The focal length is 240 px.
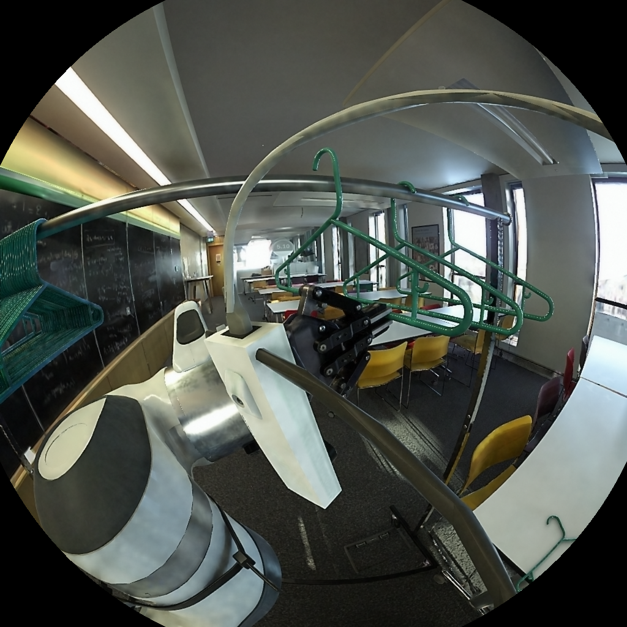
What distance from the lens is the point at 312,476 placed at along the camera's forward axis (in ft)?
0.368

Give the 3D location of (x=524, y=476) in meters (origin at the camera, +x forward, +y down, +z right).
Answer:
(0.488, 0.607, 0.788)

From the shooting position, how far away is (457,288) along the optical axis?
0.568 feet

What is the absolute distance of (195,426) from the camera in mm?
131

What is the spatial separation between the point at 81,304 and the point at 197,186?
400 millimetres

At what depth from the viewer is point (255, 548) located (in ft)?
0.333

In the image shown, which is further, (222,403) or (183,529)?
(222,403)

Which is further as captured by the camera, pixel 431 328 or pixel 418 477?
pixel 431 328

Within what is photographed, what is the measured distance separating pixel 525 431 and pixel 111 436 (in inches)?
56.55

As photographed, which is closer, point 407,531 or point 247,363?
point 247,363

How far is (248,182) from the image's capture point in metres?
0.072

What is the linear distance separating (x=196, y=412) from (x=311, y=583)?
124.3 cm

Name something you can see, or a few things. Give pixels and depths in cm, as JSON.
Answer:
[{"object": "green hanger", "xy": [468, 302], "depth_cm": 16.5}, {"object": "yellow chair", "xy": [517, 438], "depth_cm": 76.3}, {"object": "clothes rack", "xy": [78, 217], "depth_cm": 20.8}]

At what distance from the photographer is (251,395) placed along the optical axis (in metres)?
0.096

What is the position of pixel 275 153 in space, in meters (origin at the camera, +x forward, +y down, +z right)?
(0.062, -0.050, -0.012)

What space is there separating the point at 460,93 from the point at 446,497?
0.085m

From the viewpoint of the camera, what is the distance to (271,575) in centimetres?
8.8

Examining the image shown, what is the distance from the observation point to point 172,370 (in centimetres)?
15.2
